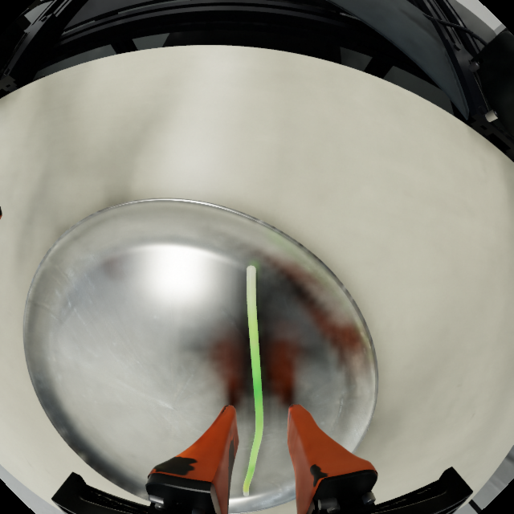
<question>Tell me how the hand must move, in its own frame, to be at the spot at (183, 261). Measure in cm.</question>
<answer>Using the gripper's own axes, the move from the fingertips to the spot at (183, 261) is 4.4 centimetres to the left, 9.6 centimetres up and 1.1 centimetres forward.</answer>
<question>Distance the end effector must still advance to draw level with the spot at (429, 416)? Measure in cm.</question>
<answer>That'd be 1.5 centimetres.</answer>
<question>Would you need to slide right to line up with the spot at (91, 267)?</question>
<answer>Nope.</answer>
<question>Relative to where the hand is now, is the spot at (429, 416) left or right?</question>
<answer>Going by the photo, right.</answer>
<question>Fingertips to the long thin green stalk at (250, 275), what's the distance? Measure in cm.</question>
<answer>I'd put it at 9.0 centimetres.</answer>
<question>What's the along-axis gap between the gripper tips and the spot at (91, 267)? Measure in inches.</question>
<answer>Close to 0.4 inches.</answer>
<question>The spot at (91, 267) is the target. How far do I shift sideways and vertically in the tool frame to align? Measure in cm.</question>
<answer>To center the spot at (91, 267) on the tool axis, the gripper moves 10.9 centimetres to the left and 9.2 centimetres up.</answer>
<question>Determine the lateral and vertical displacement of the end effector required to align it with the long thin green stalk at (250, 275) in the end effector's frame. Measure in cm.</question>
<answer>You'd move 0.6 centimetres to the left and 9.0 centimetres up.</answer>
